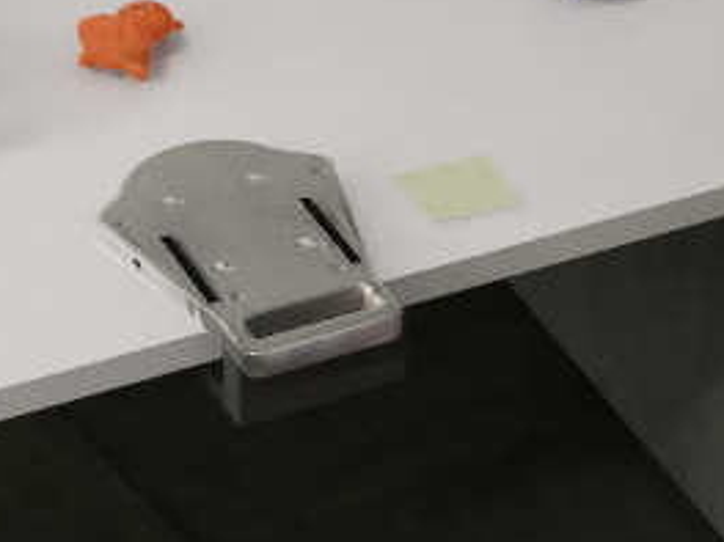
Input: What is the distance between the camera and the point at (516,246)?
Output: 2.37 metres
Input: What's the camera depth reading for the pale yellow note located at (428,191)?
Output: 2.43 metres
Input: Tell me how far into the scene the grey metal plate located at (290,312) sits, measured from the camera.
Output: 2.28 metres
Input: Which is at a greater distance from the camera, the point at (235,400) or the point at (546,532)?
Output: The point at (546,532)
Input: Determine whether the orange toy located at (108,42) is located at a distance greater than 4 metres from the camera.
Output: No
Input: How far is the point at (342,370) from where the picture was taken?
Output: 2.30 metres
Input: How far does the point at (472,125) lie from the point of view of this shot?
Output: 2.51 metres
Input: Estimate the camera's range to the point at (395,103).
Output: 2.54 metres
